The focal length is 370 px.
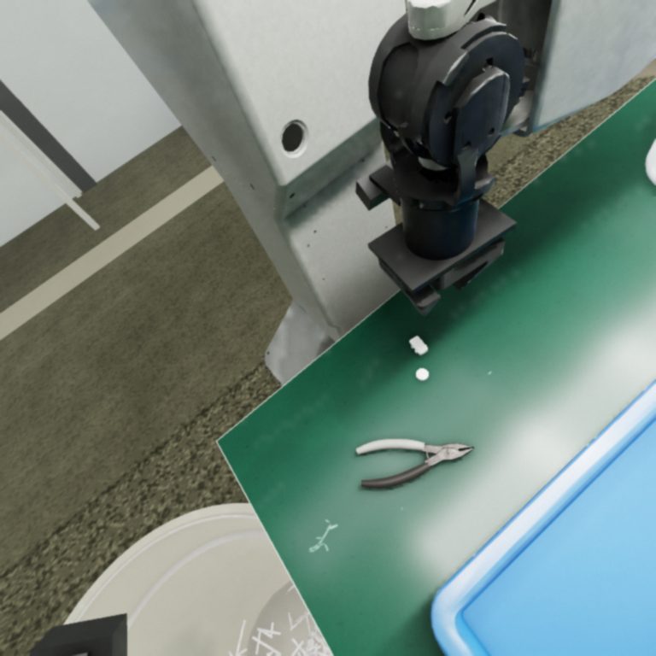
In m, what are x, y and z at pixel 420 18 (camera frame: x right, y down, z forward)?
(0.043, -0.145, 0.172)

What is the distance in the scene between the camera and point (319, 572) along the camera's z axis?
1.214 ft

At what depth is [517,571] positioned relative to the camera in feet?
1.058

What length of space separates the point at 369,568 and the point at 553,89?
41.1 cm

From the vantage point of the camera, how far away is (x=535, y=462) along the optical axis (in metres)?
0.369

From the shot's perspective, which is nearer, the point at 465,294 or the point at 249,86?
the point at 249,86

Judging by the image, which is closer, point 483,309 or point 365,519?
point 365,519

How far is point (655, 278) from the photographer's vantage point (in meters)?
0.433

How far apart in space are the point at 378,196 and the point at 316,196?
0.141 meters

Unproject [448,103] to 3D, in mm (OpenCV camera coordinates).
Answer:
(60, -111, 182)

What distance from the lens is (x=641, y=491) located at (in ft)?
1.076

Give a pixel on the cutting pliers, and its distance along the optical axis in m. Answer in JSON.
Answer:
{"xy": [438, 451], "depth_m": 0.392}

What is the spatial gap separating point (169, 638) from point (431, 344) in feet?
2.748

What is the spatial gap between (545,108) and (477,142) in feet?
0.185

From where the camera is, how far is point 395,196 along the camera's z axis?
0.323 m

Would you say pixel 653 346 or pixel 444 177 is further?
pixel 653 346

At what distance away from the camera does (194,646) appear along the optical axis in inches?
32.83

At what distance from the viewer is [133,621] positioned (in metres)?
0.670
